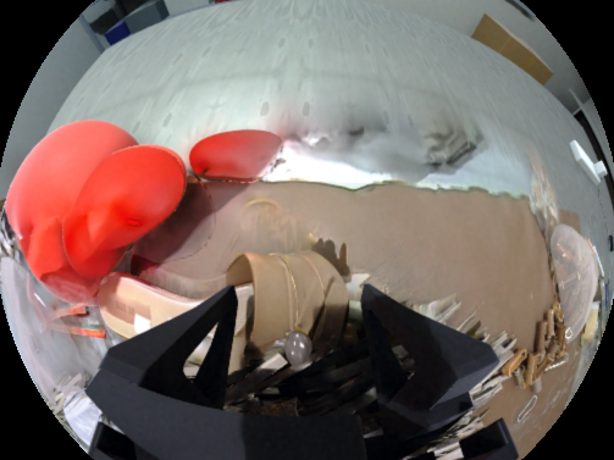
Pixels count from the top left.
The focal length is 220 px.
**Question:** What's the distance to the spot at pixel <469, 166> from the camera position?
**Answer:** 180 millimeters

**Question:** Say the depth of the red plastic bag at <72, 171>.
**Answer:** 93 millimeters

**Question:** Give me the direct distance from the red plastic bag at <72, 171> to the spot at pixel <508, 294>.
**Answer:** 412 millimeters

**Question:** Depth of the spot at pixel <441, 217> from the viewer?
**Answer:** 162 millimeters

